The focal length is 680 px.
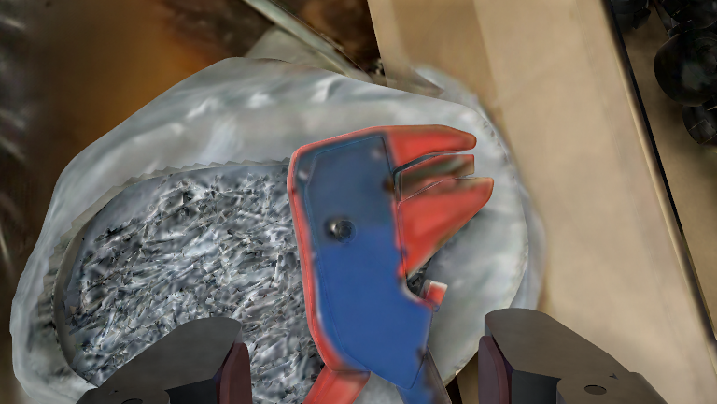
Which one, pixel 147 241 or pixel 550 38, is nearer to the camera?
pixel 550 38

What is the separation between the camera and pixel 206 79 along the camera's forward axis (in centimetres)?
30.5

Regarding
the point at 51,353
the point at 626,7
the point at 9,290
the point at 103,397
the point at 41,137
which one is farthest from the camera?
the point at 626,7

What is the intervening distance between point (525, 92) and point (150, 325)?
17.9 cm

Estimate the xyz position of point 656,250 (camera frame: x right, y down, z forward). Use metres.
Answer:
(0.097, 0.016, 0.220)

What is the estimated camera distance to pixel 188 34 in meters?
0.381

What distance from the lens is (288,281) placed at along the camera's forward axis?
0.278 m

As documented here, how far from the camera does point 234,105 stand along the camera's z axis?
28.8 centimetres

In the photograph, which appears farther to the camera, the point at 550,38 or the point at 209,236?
the point at 209,236

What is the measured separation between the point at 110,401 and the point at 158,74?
0.246m

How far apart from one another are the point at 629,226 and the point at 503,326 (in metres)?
0.064

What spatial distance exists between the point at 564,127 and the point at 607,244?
4.8cm

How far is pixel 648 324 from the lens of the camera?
0.225 meters

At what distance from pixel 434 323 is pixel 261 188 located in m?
0.098

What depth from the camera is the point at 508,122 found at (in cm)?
28.6

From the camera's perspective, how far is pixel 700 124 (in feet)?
1.104

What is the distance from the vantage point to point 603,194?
0.242 meters

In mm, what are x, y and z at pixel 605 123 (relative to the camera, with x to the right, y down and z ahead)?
(88, -28, 242)

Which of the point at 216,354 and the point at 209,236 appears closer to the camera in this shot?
the point at 216,354

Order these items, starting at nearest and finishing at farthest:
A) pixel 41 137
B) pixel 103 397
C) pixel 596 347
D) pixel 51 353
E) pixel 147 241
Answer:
pixel 103 397 < pixel 596 347 < pixel 51 353 < pixel 147 241 < pixel 41 137

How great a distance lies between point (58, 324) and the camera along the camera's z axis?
27.2 cm

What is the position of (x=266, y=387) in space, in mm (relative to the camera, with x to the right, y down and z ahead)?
(-35, 70, 256)

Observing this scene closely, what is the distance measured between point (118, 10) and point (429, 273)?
0.241 meters
